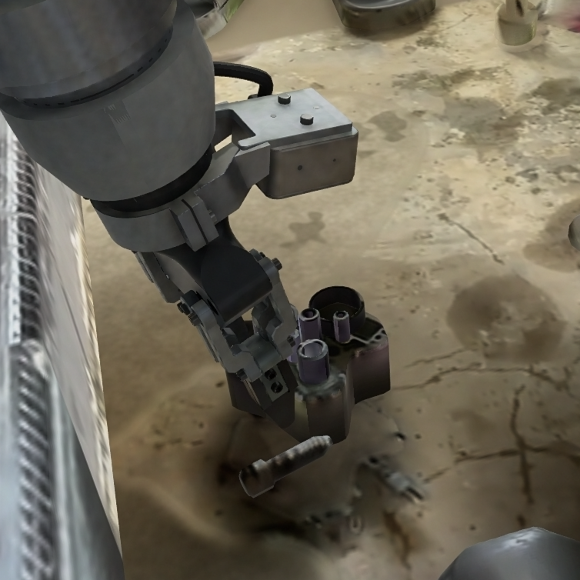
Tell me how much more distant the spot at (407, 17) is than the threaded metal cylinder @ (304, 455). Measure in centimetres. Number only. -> 46.4
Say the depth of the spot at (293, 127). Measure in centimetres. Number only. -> 38.4
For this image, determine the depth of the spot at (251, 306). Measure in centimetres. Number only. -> 39.2
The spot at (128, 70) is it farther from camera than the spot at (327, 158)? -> nope
